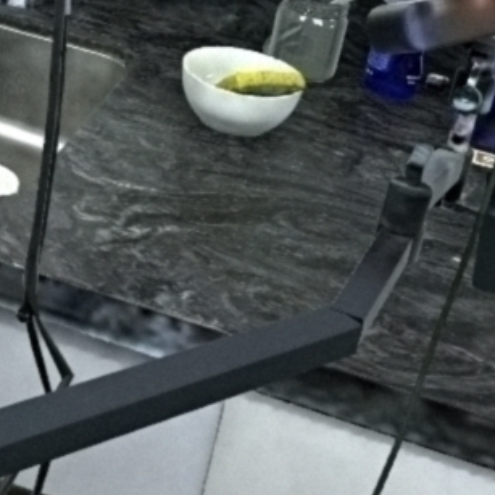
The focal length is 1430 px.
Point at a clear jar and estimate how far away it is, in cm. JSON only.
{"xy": [303, 33], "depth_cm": 146.7}
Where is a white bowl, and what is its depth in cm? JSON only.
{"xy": [239, 115], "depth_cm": 131.4}
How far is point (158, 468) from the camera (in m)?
1.099
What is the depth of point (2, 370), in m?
1.118
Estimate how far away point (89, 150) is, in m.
1.269
